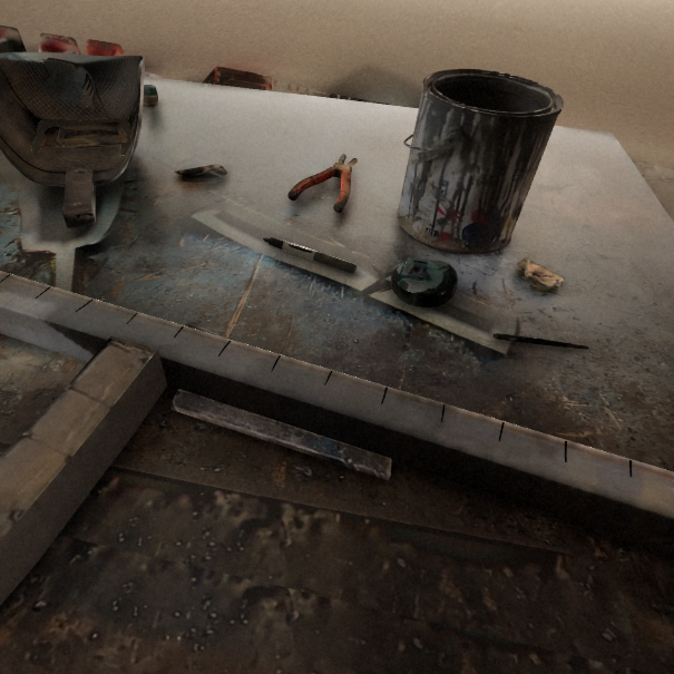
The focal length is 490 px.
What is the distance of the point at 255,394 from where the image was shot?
0.441 meters

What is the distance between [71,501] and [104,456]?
42 millimetres

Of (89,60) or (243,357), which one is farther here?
(89,60)

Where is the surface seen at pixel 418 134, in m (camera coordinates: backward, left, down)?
(-0.671, -0.109, -0.273)

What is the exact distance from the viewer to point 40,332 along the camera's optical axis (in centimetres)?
48.8

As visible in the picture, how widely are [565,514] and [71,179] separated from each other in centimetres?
75.7

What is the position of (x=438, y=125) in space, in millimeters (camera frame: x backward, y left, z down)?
(-629, -127, -267)

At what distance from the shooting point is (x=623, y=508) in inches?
15.19

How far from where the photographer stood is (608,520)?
0.401m

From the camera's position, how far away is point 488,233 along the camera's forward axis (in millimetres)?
694

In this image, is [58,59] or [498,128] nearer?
[498,128]

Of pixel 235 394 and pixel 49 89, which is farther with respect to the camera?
pixel 49 89

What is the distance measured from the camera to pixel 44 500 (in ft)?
1.125

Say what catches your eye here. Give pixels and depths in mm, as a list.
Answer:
- grey rectangular beam (619, 489): 390 mm
- grey flat bar (294, 440): 442 mm
- green tape measure (414, 280): 599 mm
- paint can (472, 146): 615 mm

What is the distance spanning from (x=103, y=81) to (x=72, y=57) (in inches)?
2.49

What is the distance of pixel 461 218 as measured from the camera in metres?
0.678

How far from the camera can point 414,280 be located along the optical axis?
1.964ft

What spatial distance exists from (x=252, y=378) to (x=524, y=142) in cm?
44.4
